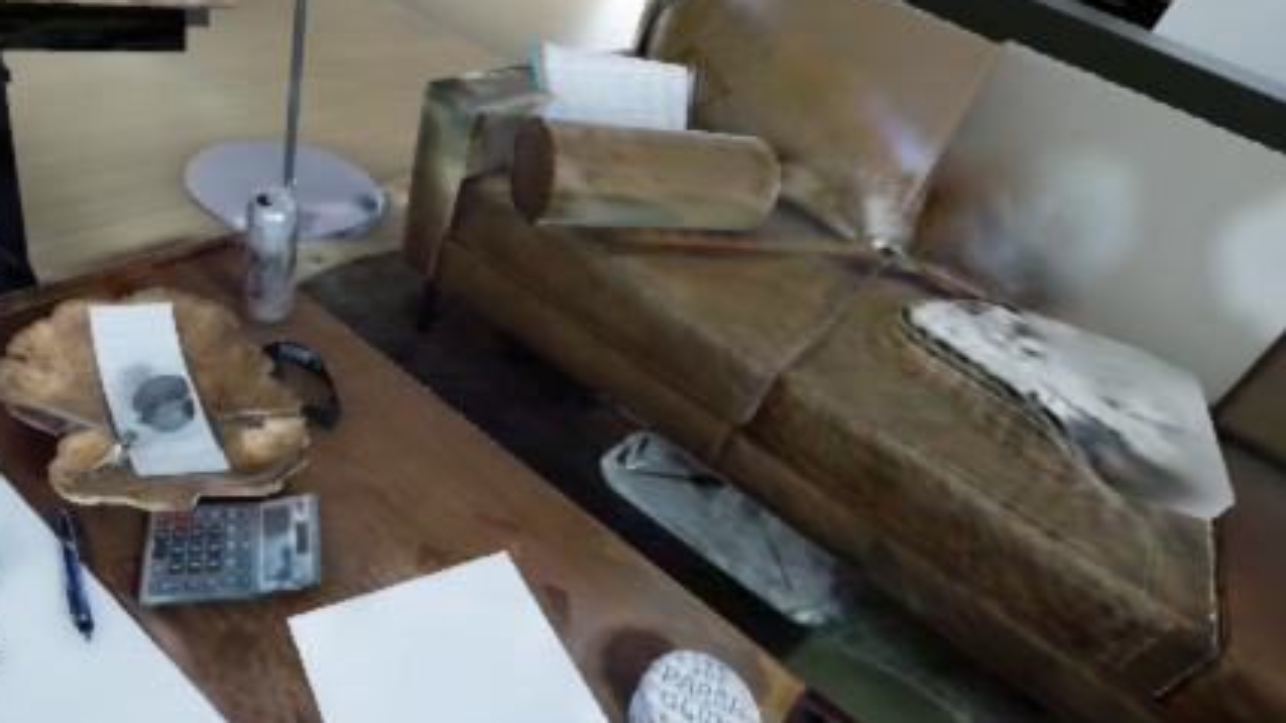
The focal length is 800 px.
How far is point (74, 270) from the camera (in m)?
1.552
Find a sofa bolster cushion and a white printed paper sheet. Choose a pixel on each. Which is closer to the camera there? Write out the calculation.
Sofa bolster cushion: at (706, 198), depth ≈ 136.5 cm
White printed paper sheet: at (509, 706), depth ≈ 67.3 cm
Compare the depths: 67.3 < 136.5
Closer to the camera: white printed paper sheet
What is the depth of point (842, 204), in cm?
157.4
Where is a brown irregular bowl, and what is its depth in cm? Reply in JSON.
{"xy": [237, 403], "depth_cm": 82.0}
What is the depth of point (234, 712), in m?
0.609
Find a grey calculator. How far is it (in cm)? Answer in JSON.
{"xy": [228, 555], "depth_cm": 69.3}
